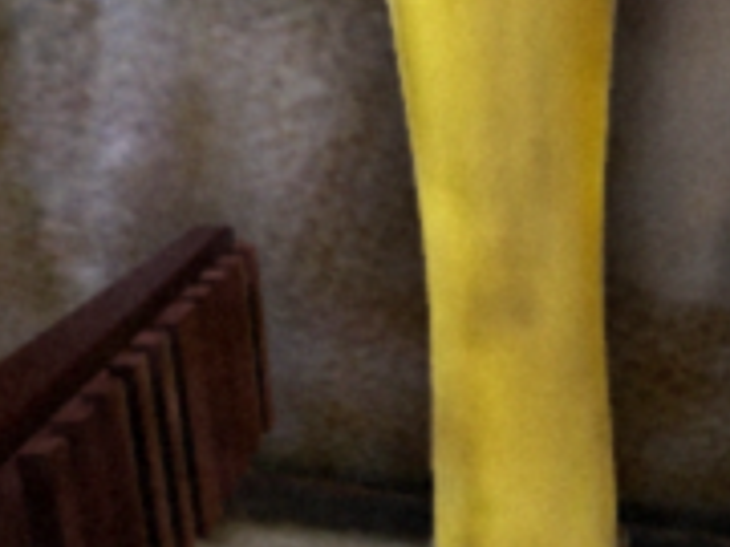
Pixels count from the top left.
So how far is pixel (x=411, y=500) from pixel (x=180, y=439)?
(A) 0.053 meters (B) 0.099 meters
(A) 0.053 meters
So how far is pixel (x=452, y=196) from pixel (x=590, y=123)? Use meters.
0.014 meters.
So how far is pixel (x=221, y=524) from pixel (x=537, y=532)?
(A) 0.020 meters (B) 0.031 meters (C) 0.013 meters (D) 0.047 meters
(D) 0.047 meters
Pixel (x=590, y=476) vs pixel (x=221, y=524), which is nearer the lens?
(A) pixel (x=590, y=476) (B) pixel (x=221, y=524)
(A) pixel (x=590, y=476)
